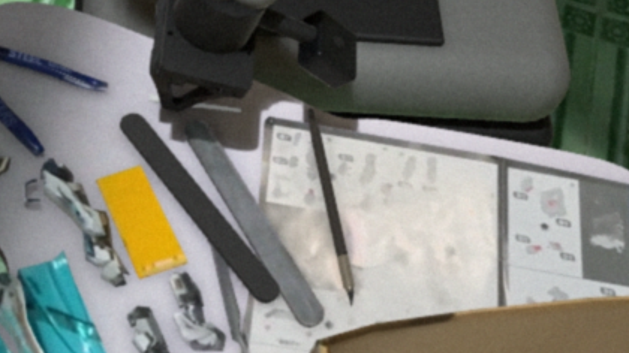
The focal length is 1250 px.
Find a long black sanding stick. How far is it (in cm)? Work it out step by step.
Position in the image: (214, 225)
Endpoints: (125, 115), (273, 300)
Apparent span = sqrt((273 - 125)^2 + (300 - 115)^2) = 237 px
Real span ≈ 18.2 cm
Depth = focal length * real span / apparent span = 1250 * 18.2 / 237 = 96.0 cm
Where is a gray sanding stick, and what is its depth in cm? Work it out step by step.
Position in the image: (211, 162)
Endpoints: (191, 121), (317, 325)
Apparent span = sqrt((317 - 191)^2 + (325 - 121)^2) = 240 px
Real span ≈ 18.4 cm
Depth = focal length * real span / apparent span = 1250 * 18.4 / 240 = 95.8 cm
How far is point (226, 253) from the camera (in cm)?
88.2
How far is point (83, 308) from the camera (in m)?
0.849
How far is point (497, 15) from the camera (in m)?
1.205
